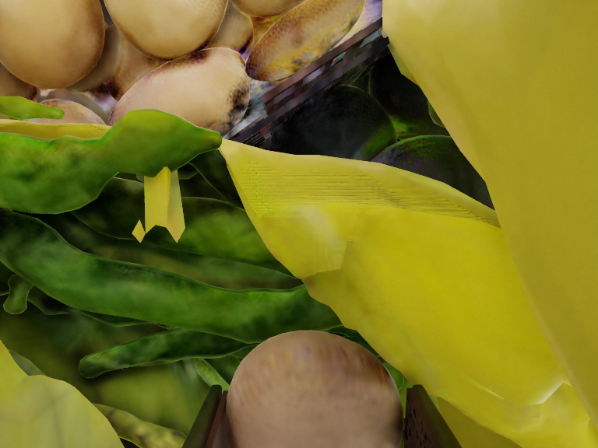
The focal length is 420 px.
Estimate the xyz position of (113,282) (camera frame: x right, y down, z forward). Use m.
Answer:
(-0.089, 0.028, 0.201)

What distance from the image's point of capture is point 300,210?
12.2 centimetres

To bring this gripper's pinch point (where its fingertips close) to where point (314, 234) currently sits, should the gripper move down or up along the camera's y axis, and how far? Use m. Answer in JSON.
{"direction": "up", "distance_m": 0.069}

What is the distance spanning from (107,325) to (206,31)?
0.666ft

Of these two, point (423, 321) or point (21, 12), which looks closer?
point (423, 321)

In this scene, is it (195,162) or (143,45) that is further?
(143,45)

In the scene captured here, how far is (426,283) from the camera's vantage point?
122 mm

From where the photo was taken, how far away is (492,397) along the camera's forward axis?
14.0cm

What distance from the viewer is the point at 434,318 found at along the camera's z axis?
13.1 centimetres

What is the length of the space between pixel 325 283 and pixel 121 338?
16.4cm

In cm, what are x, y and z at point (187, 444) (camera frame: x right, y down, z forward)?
(-3.2, 6.4, 12.2)

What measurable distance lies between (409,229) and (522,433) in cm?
9.5

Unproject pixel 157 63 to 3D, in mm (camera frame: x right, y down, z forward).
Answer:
(-108, -123, 322)

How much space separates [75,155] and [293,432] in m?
0.148

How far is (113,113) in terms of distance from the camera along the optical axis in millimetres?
291

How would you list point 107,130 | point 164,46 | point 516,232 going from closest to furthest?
point 516,232 → point 107,130 → point 164,46

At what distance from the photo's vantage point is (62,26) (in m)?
0.264

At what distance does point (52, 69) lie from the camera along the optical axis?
27.6 centimetres

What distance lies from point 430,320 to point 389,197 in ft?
0.136

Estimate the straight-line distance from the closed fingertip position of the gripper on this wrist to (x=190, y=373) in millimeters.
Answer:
124

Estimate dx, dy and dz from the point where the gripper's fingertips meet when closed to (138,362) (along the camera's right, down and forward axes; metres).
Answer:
(-0.097, 0.006, 0.081)

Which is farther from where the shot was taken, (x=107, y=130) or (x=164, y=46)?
(x=164, y=46)

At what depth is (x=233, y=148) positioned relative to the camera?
0.730 feet

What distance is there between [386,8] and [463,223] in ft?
0.520

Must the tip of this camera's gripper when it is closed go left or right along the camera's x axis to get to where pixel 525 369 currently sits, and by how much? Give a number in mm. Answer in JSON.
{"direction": "right", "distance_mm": 54}

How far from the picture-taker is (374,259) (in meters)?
0.146

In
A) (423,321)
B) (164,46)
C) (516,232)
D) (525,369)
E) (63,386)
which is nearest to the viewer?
(516,232)
